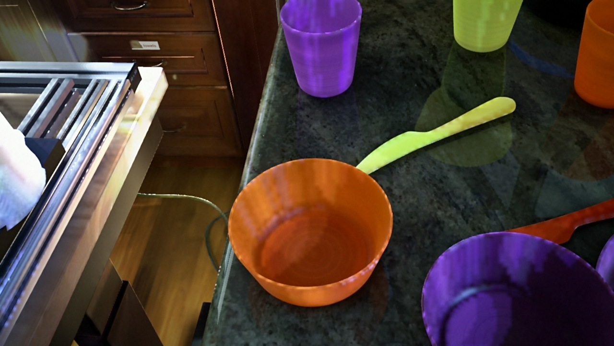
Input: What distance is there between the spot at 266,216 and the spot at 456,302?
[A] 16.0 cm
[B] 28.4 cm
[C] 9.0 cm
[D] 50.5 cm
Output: [A] 16.0 cm
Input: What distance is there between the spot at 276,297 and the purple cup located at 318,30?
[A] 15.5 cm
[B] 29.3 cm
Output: [B] 29.3 cm
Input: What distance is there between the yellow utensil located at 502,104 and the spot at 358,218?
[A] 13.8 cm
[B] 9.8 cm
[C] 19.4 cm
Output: [C] 19.4 cm
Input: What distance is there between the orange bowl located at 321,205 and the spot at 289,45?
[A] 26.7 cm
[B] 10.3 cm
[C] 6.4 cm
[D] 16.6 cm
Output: [D] 16.6 cm
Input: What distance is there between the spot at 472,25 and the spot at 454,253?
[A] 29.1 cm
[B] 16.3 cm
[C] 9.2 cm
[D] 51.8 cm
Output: [A] 29.1 cm
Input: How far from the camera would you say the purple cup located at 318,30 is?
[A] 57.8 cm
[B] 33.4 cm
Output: [A] 57.8 cm
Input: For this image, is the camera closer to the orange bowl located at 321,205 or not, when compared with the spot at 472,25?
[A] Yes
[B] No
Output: [A] Yes
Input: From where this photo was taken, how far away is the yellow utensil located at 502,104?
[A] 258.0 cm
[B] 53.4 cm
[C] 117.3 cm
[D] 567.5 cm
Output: [B] 53.4 cm
